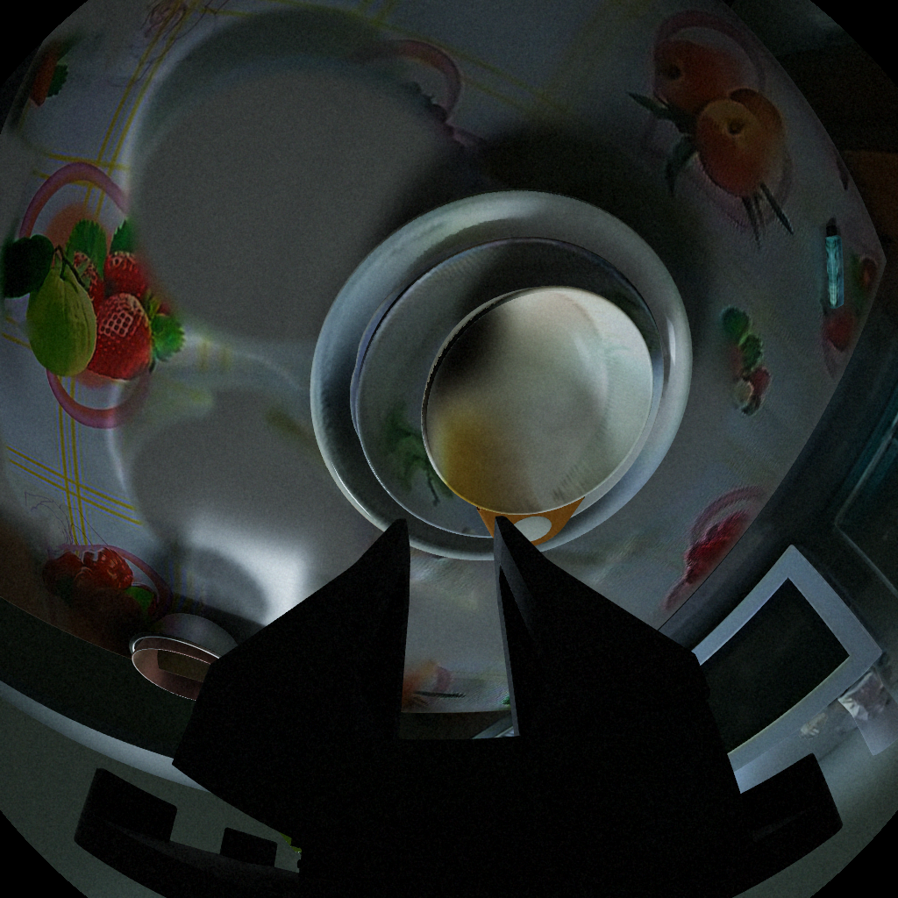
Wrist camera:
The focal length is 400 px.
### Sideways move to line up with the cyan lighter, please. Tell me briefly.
Close to 32.7 cm right.

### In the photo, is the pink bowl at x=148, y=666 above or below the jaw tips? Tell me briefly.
In the photo, the pink bowl at x=148, y=666 is below the jaw tips.

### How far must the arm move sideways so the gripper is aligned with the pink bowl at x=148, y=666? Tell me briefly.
Roughly 28.0 cm left.

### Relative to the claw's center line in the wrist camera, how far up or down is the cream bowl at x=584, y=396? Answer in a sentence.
I'd say 0.3 cm up.

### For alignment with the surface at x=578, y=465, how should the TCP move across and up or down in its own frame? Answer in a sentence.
The alignment correction needed for the surface at x=578, y=465 in the gripper frame is 6.8 cm right and 2.7 cm down.

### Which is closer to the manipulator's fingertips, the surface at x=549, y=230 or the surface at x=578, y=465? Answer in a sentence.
I'd say the surface at x=578, y=465.

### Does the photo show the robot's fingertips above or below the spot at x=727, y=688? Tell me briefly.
In the photo, the robot's fingertips are above the spot at x=727, y=688.

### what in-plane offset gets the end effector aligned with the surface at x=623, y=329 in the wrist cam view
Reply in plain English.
7.6 cm right and 4.9 cm up in the gripper's own frame.

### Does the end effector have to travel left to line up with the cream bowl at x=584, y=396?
No.

